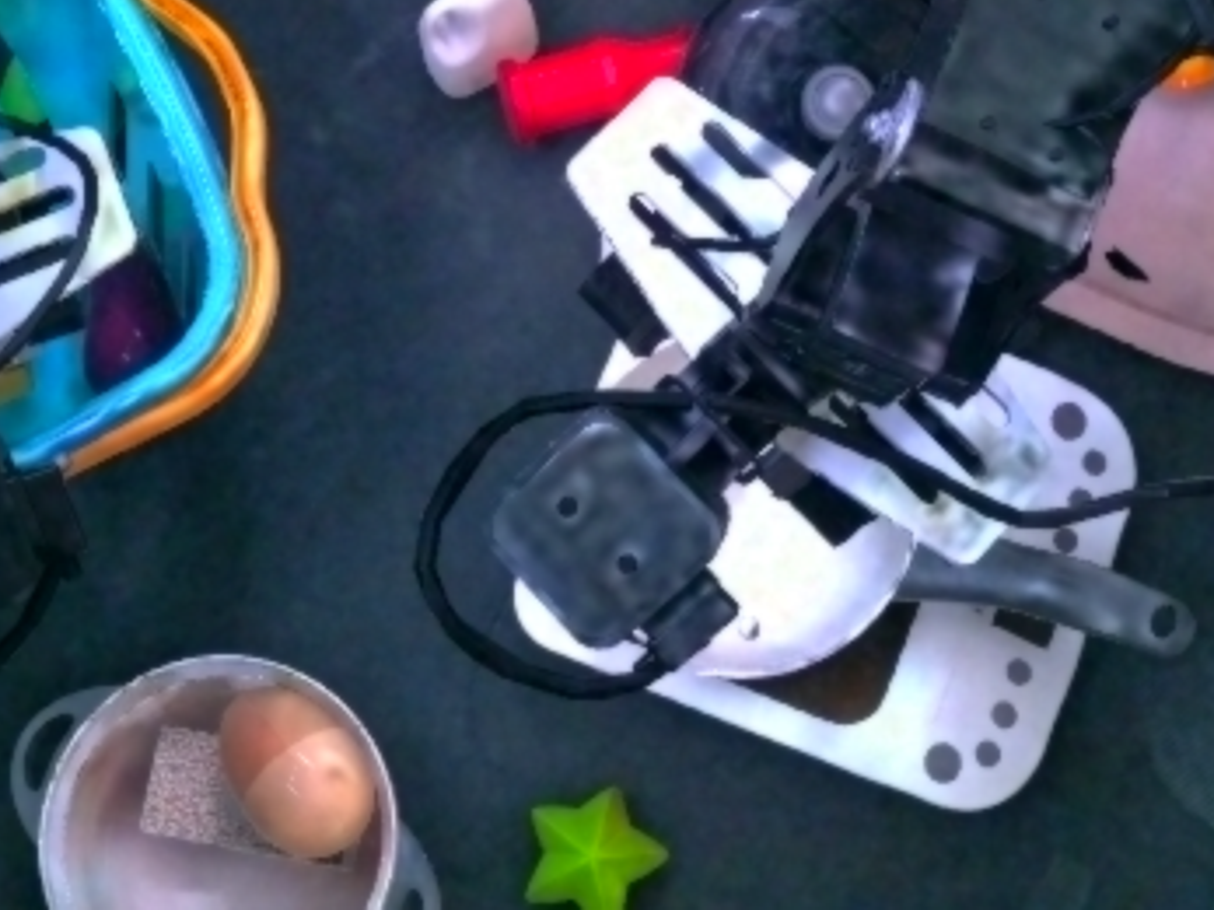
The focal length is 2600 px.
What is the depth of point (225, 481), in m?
0.93
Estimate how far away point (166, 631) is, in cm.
90.9
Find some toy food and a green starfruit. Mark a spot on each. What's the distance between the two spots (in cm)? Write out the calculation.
Toy food: at (288, 719), depth ≈ 83.4 cm
Green starfruit: at (593, 866), depth ≈ 83.4 cm
Difference across the image ≈ 10.9 cm
Depth difference = 83.4 - 83.4 = 0.0 cm
Distance = √(difference across the image² + depth difference²) = √(10.9² + 0.0²) = 10.9 cm
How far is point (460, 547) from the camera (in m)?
0.91
